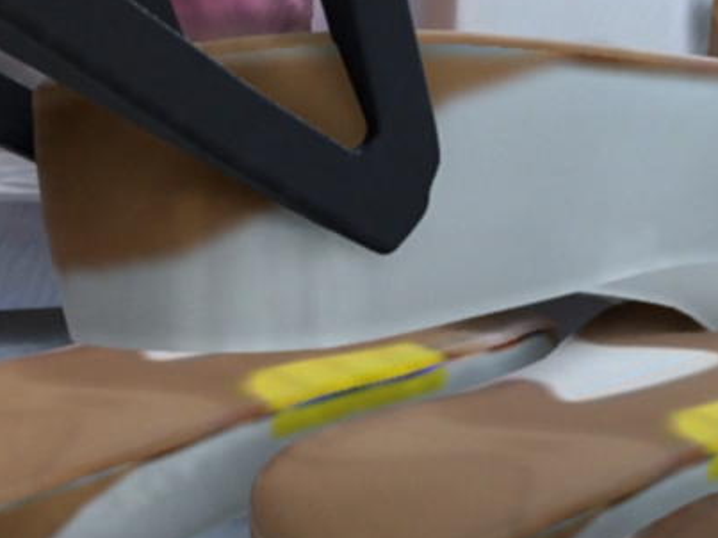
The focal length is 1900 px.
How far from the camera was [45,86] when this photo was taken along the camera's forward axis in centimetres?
27.7

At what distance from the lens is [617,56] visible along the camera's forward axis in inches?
10.81

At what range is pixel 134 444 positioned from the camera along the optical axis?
17.78 inches

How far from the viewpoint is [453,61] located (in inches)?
10.31

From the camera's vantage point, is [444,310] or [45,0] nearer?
[45,0]

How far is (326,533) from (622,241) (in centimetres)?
16.4

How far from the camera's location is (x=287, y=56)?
0.838 feet

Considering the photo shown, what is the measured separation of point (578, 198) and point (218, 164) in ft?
0.19

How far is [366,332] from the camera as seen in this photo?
263mm

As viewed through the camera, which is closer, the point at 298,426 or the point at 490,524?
the point at 490,524

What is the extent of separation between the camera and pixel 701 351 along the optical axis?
0.54 meters

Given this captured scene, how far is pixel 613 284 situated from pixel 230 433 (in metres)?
0.13

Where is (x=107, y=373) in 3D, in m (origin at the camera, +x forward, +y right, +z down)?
(0.499, -0.066, 0.027)

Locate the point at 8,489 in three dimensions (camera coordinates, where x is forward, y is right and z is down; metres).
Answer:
(0.427, -0.079, 0.050)

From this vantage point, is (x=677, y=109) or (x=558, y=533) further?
(x=558, y=533)

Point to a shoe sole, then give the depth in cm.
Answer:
(685, 138), 28.3 cm

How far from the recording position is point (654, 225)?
0.28 meters

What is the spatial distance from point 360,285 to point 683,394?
0.26 metres
